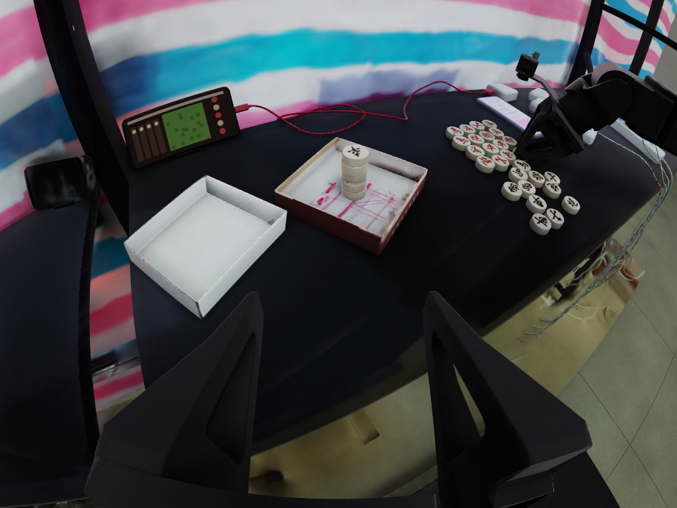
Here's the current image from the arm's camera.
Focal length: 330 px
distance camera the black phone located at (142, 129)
about 37.3 cm

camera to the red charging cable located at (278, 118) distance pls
about 43.8 cm

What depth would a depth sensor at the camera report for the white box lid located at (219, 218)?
about 32.7 cm

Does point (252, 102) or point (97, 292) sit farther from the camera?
point (97, 292)

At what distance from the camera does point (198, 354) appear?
about 8.0 cm

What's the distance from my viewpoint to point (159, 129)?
about 38.2 cm

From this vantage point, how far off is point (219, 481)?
about 7.1 cm

